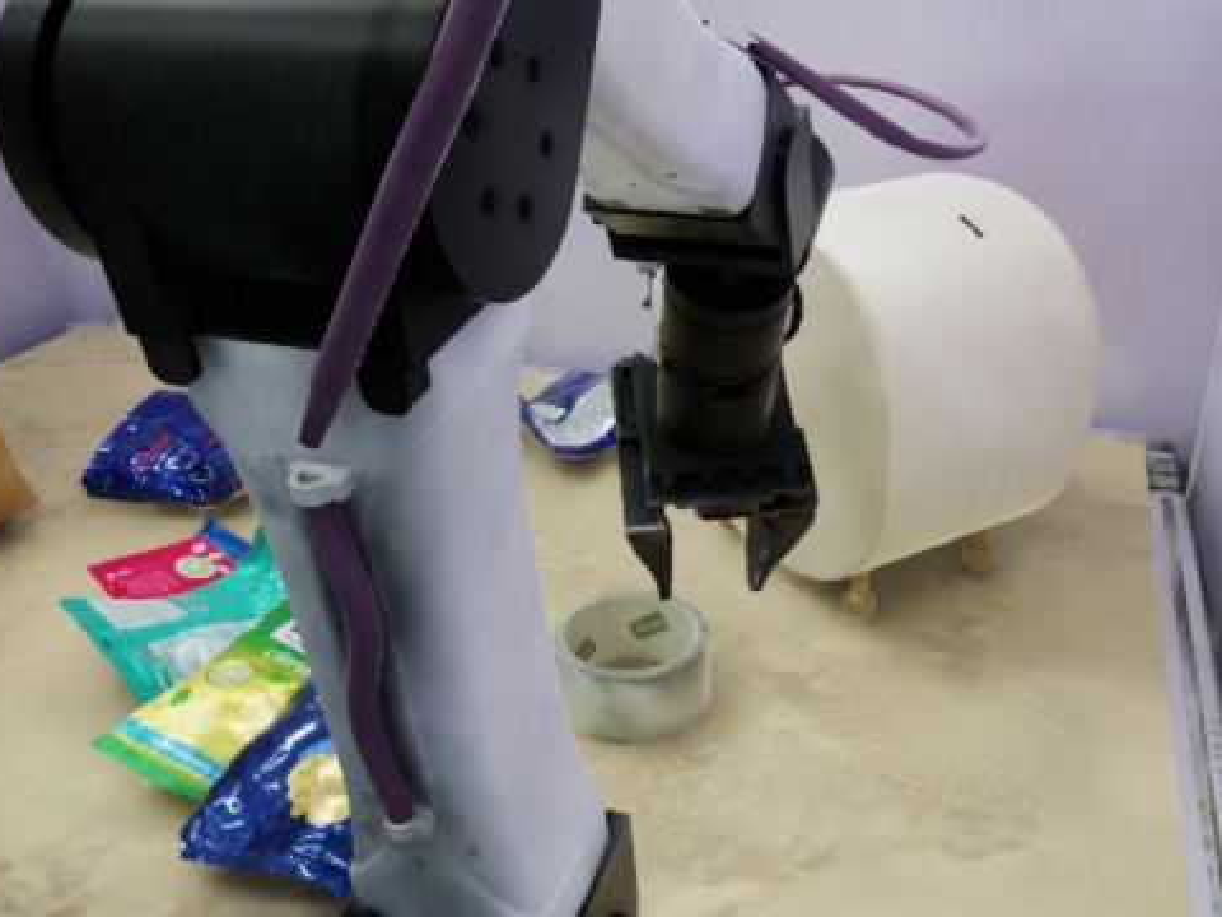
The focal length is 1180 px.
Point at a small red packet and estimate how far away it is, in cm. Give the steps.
Position in the image: (179, 576)
Endpoints: (102, 588), (223, 555)
Span in the image = sqrt((223 - 102)^2 + (588 - 555)^2) = 125 px
Real span ≈ 8.3 cm
Distance from the camera = focal length * real span / span in the image = 1180 * 8.3 / 125 = 78.4 cm
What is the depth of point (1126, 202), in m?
0.95
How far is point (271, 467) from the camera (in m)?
0.25
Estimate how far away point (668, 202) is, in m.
0.42
